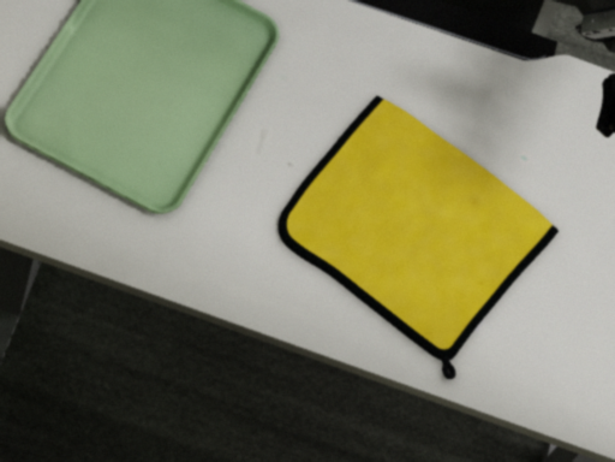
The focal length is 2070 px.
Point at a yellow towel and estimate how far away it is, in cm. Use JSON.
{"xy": [428, 226], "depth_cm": 279.6}
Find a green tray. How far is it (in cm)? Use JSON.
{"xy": [132, 93], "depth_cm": 279.5}
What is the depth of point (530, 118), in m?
2.926
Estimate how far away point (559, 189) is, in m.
2.881
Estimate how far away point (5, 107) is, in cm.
274.2
